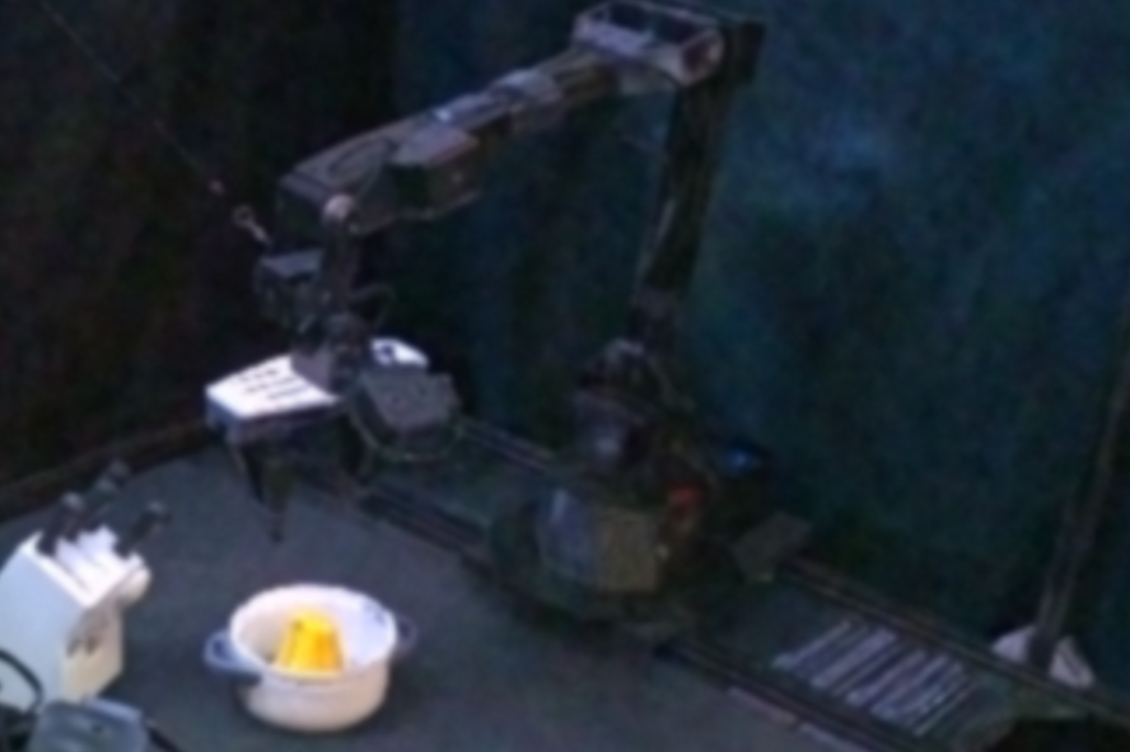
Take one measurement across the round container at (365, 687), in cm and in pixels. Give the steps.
Real size ≈ 12.4 cm
Edges: (238, 610), (382, 699)
Size in the image = √((382 − 238)² + (699 − 610)²) = 169 px
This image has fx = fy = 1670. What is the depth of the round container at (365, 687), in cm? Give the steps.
Distance = focal length × real size / size in the image = 1670 × 12.4 / 169 = 122.5 cm
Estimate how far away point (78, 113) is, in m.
1.34
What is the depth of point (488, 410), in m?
1.67
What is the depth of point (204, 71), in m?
1.43
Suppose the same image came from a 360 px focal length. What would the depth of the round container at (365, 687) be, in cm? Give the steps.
Distance = focal length × real size / size in the image = 360 × 12.4 / 169 = 26.4 cm
